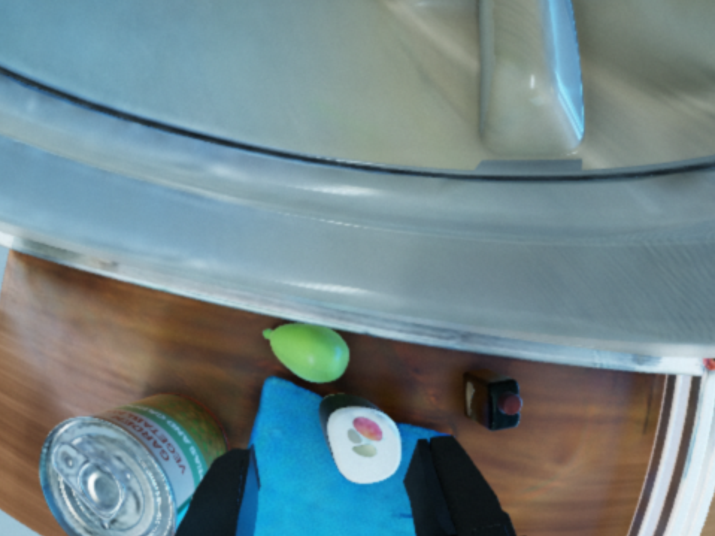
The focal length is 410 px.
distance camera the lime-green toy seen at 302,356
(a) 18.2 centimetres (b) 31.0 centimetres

a

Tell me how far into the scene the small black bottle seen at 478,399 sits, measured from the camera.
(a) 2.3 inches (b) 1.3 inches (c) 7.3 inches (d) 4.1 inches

c

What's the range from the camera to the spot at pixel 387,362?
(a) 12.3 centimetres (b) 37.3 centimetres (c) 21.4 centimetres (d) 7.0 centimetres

c

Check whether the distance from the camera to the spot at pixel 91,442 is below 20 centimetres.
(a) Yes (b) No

a

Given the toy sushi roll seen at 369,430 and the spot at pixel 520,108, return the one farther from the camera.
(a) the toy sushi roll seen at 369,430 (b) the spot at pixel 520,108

a

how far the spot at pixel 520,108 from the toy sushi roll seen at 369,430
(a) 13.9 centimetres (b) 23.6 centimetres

a

